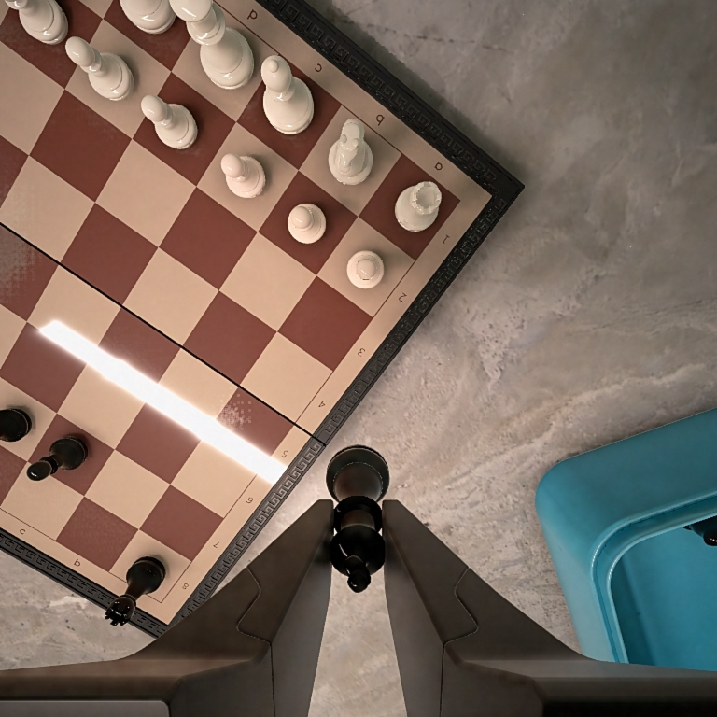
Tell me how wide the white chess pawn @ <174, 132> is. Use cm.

about 1.4 centimetres

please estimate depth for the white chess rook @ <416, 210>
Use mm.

about 144 millimetres

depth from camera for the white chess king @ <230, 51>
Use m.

about 0.145 metres

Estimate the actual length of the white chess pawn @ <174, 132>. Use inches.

about 0.9 inches

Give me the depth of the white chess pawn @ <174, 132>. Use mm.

about 154 millimetres

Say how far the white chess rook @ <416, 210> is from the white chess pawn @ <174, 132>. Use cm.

about 10.0 centimetres

